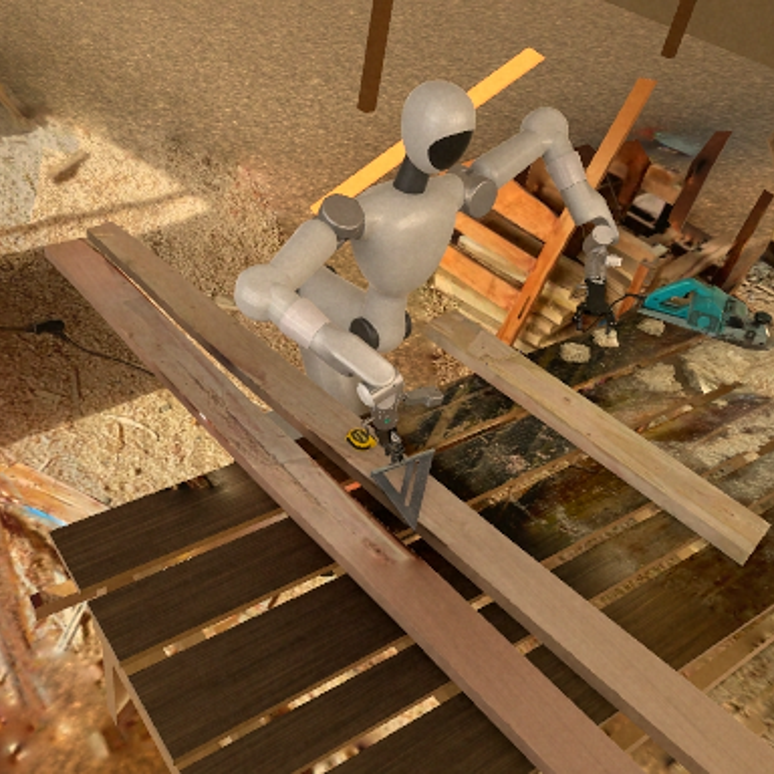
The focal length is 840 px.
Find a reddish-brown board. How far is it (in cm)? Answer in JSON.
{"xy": [400, 595], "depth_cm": 172.3}
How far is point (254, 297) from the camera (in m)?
1.81
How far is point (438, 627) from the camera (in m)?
1.67
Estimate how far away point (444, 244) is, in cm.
215.4
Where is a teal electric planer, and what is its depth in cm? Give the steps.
Position in the image: (738, 319)
Opposite edges: (692, 328), (708, 284)
Apparent size = sqrt((708 - 692)^2 + (328 - 284)^2) = 47 px
Real size ≈ 14.6 cm
Depth = focal length * real size / apparent size = 840 * 14.6 / 47 = 260.9 cm
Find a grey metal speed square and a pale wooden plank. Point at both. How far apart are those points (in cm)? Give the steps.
Grey metal speed square: pixel (422, 476), depth ≈ 197.6 cm
Pale wooden plank: pixel (654, 478), depth ≈ 205.4 cm
Gap across the image ≈ 57.6 cm
Depth gap = 205.4 - 197.6 = 7.8 cm
Total distance = sqrt(gap across the image^2 + depth gap^2) = sqrt(57.6^2 + 7.8^2) = 58.1 cm
